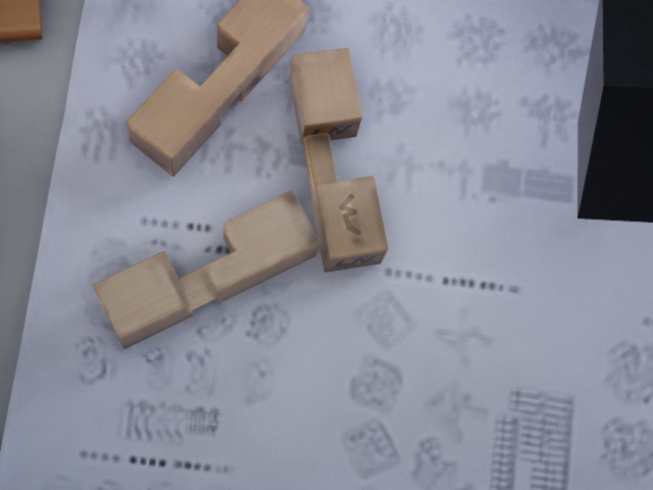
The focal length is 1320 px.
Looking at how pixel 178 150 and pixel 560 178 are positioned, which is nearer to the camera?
pixel 178 150

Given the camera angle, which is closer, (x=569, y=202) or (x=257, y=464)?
(x=257, y=464)

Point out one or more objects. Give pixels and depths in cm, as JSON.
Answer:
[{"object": "notched square bar", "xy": [281, 232], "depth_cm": 41.6}, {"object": "notched wood stick", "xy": [243, 40], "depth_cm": 43.2}]

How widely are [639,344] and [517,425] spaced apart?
0.050m

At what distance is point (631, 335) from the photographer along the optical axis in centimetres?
43.7

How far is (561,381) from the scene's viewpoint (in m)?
0.431

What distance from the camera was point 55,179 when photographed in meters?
0.436

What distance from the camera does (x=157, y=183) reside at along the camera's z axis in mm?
438

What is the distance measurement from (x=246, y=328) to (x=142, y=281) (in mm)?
39

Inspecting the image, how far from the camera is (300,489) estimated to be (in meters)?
0.414

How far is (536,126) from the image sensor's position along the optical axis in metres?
0.454

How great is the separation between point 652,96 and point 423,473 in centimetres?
21.5

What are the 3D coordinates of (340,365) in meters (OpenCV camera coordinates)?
(0.004, 0.039, 0.426)

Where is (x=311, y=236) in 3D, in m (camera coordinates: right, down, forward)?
(-0.005, -0.003, 0.416)

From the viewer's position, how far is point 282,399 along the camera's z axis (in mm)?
422

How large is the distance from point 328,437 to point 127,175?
10.9 cm

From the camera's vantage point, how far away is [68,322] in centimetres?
42.4

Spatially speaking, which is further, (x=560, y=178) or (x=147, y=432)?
(x=560, y=178)
